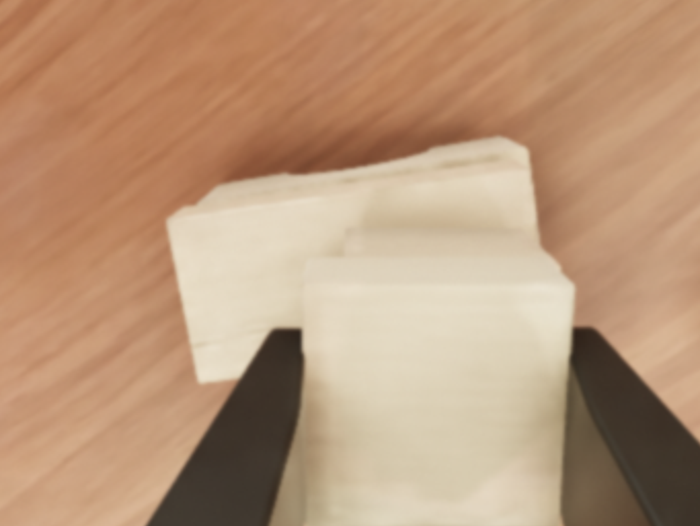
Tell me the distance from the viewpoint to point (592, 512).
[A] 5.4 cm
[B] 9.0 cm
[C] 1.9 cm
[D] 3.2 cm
B
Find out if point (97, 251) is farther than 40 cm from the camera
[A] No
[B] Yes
A
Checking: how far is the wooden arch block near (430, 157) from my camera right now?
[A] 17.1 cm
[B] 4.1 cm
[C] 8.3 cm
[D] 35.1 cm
A
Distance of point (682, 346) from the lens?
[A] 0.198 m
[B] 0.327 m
A
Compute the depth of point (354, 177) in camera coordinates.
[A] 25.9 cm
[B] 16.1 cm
B
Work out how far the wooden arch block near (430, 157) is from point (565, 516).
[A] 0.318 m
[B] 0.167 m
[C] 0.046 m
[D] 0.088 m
D
